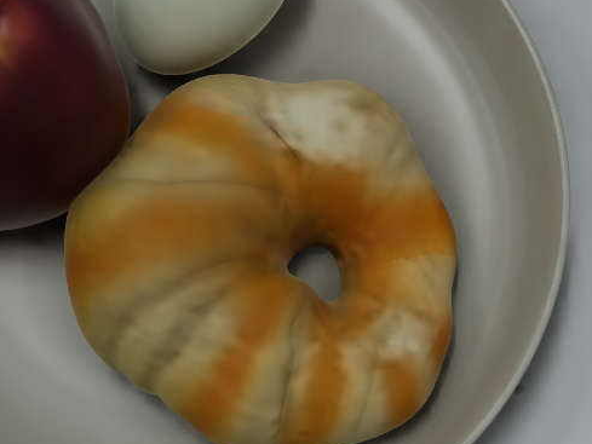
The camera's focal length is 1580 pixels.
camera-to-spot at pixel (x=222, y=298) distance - 15.8 inches
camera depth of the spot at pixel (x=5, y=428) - 17.0 inches
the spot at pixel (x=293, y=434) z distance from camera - 16.1 inches
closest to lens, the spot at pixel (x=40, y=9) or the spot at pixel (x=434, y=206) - The spot at pixel (x=40, y=9)
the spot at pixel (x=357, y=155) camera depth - 16.9 inches
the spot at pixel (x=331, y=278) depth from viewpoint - 17.7 inches
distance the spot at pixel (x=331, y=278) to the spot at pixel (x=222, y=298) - 2.2 inches
